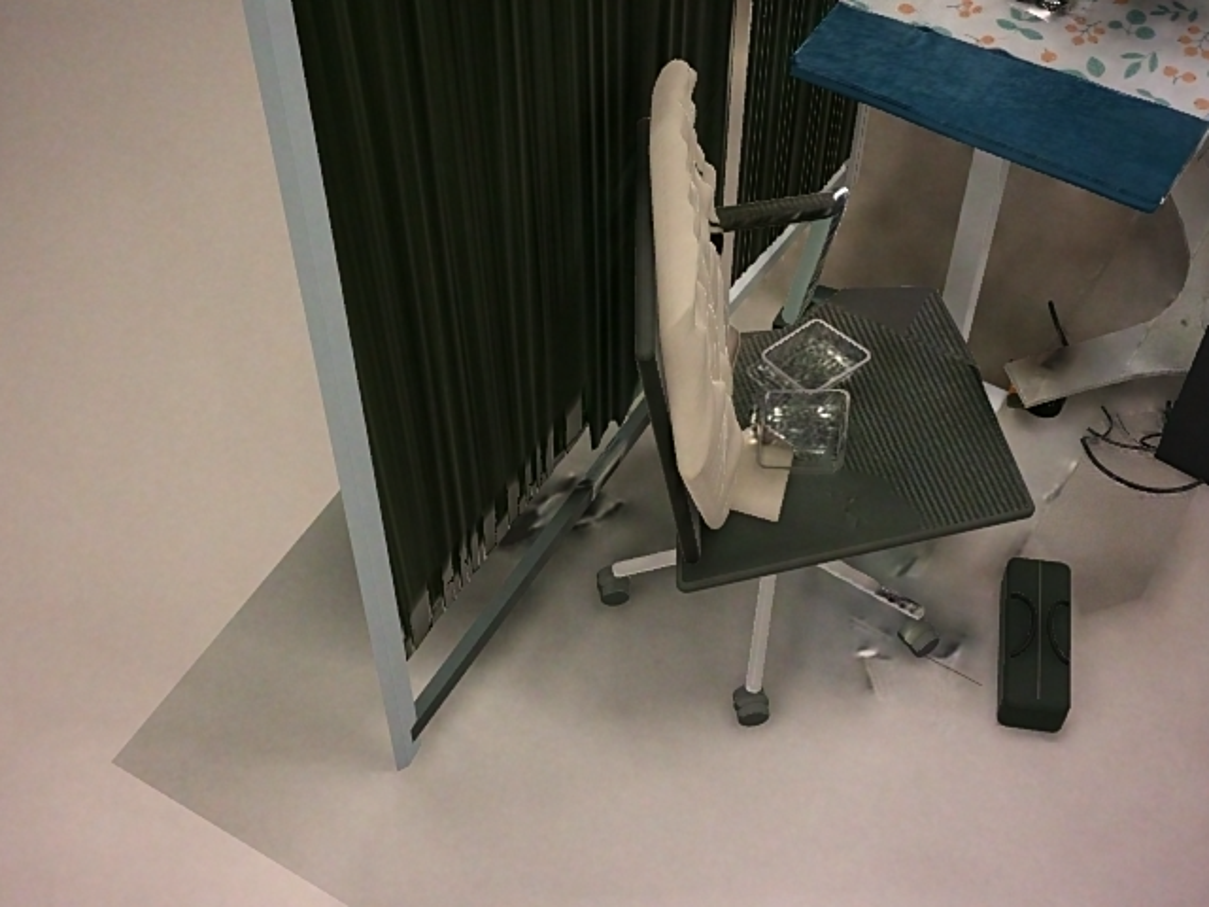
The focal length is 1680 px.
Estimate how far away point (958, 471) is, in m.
2.459
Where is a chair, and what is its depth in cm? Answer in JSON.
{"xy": [932, 393], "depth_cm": 254.5}
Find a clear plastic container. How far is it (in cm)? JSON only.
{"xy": [784, 344], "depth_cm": 258.5}
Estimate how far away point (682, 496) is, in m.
2.242
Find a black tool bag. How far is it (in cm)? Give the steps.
Position in the image: (1030, 592)
Endpoints: (1032, 730), (1038, 559)
Size in the image = √((1038 - 1032)² + (730 - 559)²) = 171 px
Actual size ≈ 28.5 cm
Distance = focal length × actual size / size in the image = 1680 × 28.5 / 171 = 280.0 cm
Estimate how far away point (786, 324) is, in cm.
264.1
